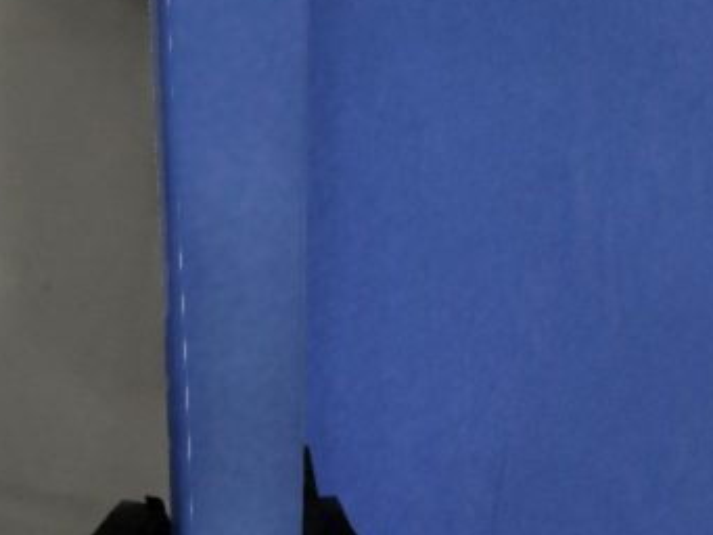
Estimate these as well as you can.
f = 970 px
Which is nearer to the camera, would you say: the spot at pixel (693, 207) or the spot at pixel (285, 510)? The spot at pixel (285, 510).
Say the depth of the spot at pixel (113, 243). Roughly 23.7cm.
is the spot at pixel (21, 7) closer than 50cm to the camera Yes.
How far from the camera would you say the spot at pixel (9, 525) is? Roughly 22.5cm.
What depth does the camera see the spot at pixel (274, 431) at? Roughly 8.5cm.
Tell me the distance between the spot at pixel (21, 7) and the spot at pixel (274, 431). Roughly 16.6cm.
